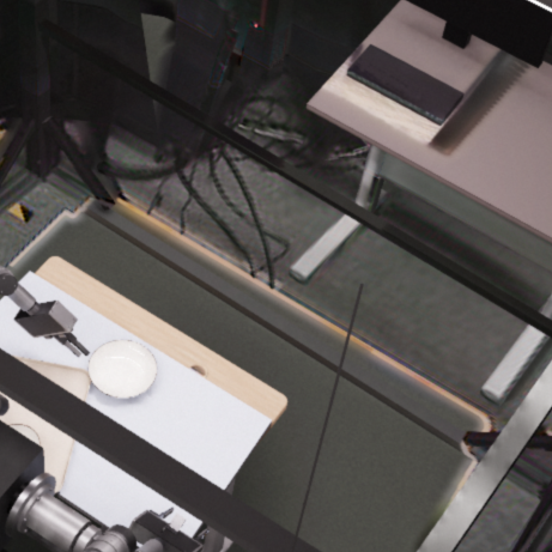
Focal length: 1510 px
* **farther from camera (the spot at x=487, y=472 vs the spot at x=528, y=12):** spot at x=528, y=12
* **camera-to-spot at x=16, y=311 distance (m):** 4.03
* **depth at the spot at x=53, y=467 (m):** 3.76
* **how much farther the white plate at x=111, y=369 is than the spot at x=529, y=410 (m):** 1.65
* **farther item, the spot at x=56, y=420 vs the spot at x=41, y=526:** spot at x=41, y=526
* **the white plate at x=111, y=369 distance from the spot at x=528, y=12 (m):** 1.62
